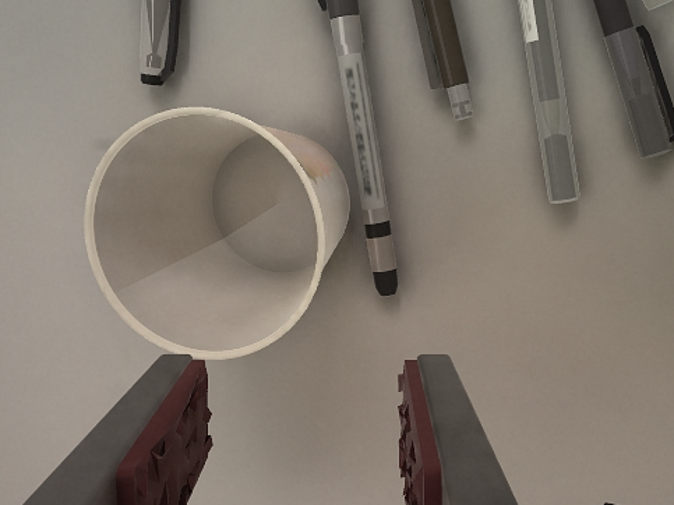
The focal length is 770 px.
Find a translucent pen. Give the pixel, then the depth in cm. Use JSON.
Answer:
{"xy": [551, 95], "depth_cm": 23.9}

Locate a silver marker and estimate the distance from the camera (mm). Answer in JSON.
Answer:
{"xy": [366, 161], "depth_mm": 258}

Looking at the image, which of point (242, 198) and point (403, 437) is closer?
point (403, 437)

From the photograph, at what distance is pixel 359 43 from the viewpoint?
9.97 inches

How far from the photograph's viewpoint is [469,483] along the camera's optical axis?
8.1 cm

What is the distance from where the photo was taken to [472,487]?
0.261 ft

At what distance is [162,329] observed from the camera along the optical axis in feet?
0.738

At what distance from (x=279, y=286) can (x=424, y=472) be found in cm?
18.2

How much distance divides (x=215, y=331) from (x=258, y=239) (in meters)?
0.056

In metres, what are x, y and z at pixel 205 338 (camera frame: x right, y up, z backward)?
(-0.038, -0.025, -0.227)

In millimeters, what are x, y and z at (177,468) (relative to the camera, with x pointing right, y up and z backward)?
(-22, -29, -105)

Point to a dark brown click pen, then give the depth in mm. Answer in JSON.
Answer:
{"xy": [455, 74], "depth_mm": 246}

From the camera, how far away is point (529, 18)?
9.33 inches

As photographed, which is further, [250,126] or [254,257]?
[254,257]

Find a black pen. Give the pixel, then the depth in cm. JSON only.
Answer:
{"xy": [630, 60], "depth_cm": 23.2}

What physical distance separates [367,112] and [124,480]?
0.188 m

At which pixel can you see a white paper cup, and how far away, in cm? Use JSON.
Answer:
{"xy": [180, 207], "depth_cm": 26.2}

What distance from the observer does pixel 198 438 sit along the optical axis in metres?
0.119

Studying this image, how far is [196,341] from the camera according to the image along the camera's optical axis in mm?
224

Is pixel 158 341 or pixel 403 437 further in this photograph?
pixel 158 341

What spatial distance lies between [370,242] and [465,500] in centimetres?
19.0

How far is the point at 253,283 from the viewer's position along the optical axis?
10.56 inches
